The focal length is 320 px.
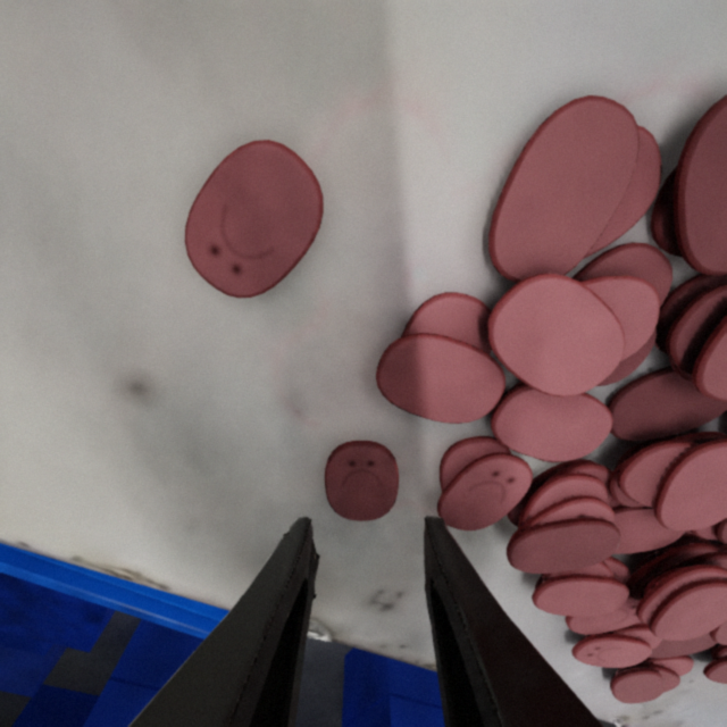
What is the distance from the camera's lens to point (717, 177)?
6.1 centimetres

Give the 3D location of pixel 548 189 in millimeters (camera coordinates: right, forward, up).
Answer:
(37, 64, 35)

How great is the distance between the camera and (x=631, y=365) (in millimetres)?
81

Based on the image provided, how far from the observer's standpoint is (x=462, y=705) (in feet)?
0.219

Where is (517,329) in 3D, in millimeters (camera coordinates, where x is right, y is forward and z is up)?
(35, 72, 8)

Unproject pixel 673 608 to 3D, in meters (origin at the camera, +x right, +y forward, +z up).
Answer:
(0.105, 0.107, -0.083)

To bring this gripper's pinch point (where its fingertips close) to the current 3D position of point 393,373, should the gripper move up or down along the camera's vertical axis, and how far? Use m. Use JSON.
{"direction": "up", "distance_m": 0.047}

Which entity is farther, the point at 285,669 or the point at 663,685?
the point at 663,685

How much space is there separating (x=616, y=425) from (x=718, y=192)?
0.060 m

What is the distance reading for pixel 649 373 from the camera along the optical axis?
87 mm

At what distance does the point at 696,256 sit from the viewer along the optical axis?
0.221 ft

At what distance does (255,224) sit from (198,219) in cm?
1.2

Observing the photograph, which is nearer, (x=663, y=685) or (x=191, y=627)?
(x=663, y=685)

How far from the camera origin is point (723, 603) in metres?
0.106

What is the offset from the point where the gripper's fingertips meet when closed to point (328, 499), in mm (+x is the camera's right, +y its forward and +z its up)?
(-13, 14, 4)

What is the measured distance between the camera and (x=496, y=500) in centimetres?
10.3

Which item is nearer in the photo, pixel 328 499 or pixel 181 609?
pixel 328 499

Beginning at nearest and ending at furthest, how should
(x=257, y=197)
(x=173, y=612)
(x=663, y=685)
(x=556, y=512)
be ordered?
(x=257, y=197) → (x=556, y=512) → (x=663, y=685) → (x=173, y=612)

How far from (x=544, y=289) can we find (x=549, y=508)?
0.235 ft

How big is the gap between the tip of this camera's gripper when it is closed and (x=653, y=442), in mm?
89

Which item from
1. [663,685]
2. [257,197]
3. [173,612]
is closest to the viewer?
[257,197]

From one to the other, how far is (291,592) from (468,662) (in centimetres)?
3.7

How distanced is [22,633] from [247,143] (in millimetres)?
1530

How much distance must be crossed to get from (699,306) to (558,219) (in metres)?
0.040

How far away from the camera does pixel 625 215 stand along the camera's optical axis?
0.225 feet

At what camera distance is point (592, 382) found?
0.255 ft

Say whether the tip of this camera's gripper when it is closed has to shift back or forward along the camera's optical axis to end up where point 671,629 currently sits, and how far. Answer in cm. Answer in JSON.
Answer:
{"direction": "forward", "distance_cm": 2.0}
